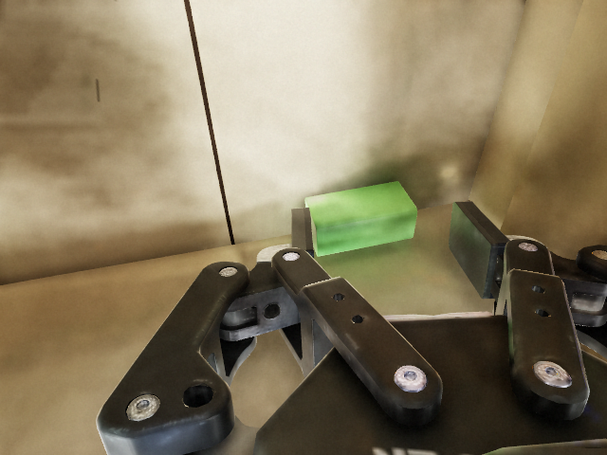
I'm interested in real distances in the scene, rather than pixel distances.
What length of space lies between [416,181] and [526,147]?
0.047 metres

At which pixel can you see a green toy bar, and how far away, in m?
(348, 218), 0.167 m

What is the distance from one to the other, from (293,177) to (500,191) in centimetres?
9.0

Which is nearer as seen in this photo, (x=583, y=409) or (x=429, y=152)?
(x=583, y=409)

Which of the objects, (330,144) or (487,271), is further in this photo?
(330,144)

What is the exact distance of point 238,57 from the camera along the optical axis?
0.450 ft

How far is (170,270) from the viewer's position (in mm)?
177

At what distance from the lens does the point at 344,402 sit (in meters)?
0.078

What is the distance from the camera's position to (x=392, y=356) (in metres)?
0.079

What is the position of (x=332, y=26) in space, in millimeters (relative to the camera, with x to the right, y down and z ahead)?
(10, -67, 138)

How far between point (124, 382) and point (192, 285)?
35mm

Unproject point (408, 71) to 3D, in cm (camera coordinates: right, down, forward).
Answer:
(3.9, -5.8, 15.4)

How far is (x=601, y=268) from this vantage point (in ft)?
0.372

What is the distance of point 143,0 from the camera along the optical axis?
121mm

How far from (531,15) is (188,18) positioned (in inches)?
4.62

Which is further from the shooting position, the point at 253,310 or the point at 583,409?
the point at 253,310

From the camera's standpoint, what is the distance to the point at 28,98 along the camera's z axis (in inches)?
5.15

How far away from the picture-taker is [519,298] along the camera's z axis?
0.094 meters
